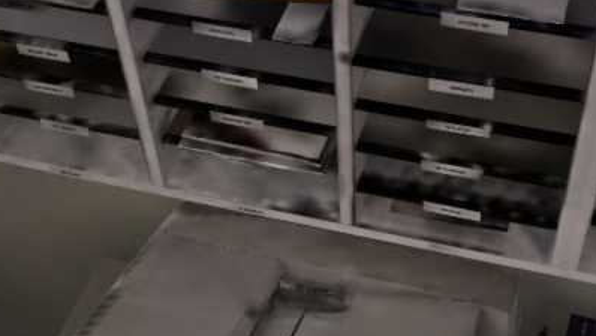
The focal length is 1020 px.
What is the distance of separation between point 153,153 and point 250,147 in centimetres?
13.0

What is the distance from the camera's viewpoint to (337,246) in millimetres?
1504

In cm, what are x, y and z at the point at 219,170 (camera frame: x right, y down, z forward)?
(-9.9, 0.3, 128.2)

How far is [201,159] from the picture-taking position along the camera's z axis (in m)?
1.296

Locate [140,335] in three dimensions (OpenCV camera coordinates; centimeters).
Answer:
(-20.4, 21.6, 131.6)

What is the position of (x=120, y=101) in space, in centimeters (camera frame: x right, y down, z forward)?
(-22.1, -8.3, 127.8)

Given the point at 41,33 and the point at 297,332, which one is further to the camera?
the point at 297,332

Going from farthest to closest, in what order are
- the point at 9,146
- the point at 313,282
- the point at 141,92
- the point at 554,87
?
the point at 313,282 > the point at 9,146 > the point at 141,92 > the point at 554,87

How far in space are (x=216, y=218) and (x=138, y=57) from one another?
475 mm

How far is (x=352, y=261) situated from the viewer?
147.0cm

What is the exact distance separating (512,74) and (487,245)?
0.852 feet

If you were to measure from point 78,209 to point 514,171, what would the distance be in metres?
1.070

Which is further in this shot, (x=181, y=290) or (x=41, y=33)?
(x=181, y=290)

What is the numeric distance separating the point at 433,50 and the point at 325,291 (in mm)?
497

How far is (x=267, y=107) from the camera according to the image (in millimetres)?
1164

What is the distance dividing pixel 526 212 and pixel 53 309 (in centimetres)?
139.5

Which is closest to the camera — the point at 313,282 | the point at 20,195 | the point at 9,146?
the point at 9,146

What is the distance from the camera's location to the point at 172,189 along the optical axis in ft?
4.149

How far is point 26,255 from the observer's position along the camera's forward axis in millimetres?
2108

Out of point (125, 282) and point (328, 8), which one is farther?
point (125, 282)

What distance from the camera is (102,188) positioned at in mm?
1853

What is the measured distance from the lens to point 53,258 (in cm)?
208.4

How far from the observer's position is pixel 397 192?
1.148 metres
